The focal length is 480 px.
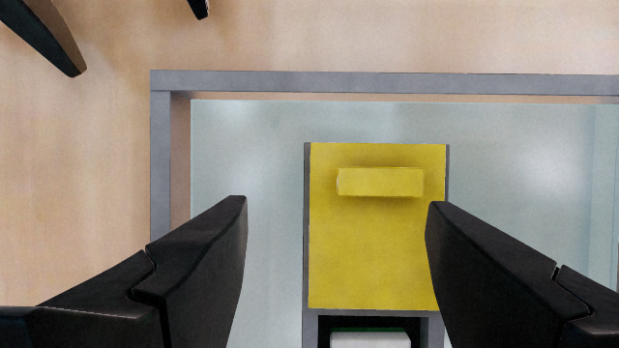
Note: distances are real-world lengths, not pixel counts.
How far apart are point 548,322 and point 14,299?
202 mm

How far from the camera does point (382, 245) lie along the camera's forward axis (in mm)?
143

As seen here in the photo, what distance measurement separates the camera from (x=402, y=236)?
14.3 centimetres

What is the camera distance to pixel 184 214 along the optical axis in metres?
0.15

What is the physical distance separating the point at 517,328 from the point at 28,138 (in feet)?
0.62

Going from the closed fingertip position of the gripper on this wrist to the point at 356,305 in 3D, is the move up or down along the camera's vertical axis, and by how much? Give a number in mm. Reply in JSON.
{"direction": "down", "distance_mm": 29}

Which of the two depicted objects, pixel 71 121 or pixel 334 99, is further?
pixel 71 121

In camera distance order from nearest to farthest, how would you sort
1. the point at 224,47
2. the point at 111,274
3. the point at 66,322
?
the point at 66,322
the point at 111,274
the point at 224,47

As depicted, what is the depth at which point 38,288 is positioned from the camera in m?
0.19

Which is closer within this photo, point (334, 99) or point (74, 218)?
point (334, 99)

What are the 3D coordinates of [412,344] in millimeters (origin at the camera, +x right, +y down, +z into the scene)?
(34, 57, 160)

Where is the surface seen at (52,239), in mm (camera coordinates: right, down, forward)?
(-103, 26, 192)

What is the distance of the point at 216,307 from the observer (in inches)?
3.34

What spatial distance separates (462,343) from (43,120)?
175 millimetres

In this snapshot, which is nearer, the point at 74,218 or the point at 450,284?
the point at 450,284

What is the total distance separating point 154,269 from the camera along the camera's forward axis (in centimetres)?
7.1

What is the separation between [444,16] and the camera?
18.5cm

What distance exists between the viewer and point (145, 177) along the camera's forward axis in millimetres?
190

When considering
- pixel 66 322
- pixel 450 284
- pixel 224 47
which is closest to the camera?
pixel 66 322

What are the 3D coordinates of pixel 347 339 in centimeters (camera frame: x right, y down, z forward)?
(1.2, 5.2, 15.0)

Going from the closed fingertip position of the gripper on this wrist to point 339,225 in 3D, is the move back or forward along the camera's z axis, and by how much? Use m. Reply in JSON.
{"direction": "forward", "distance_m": 0.031}

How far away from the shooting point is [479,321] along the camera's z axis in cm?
8.3

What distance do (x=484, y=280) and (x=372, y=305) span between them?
0.223 ft

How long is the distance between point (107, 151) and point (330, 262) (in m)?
0.10

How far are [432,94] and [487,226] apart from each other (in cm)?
5.4

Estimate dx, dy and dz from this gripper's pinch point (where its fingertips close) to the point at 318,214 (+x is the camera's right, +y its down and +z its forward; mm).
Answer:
(-5, 1, 31)

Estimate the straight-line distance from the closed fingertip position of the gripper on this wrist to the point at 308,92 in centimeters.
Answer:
4.3
